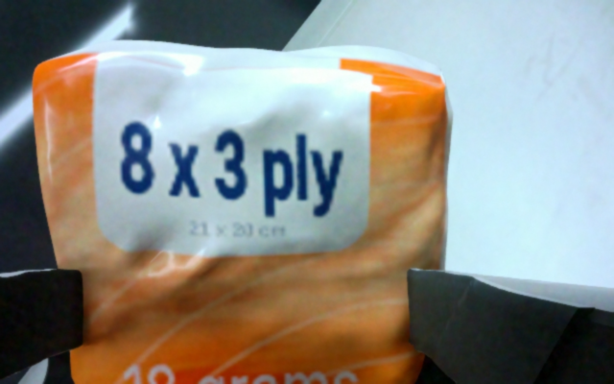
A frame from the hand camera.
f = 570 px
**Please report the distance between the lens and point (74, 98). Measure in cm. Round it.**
7

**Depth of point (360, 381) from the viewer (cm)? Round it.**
8

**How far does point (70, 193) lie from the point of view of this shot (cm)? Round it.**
7

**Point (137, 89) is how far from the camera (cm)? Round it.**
7

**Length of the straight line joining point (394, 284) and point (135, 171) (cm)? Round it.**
4

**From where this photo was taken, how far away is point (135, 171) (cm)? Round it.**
7

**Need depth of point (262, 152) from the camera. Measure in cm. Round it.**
7

